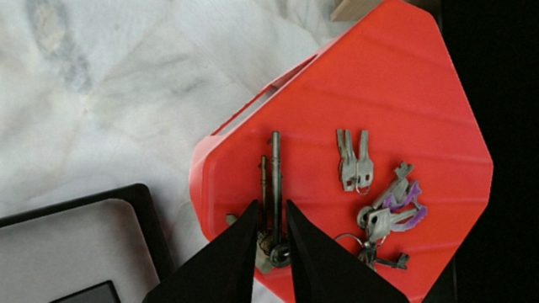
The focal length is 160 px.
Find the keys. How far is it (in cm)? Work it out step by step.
Position in the image: (267, 253)
Opposite edges: (272, 131), (272, 267)
Span in the image = 267 - 131 = 136 px
True span ≈ 9.2 cm
Distance = focal length × true span / span in the image = 160 × 9.2 / 136 = 10.8 cm
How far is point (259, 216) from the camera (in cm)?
11.7
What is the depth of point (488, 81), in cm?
40.9
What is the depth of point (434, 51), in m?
0.155
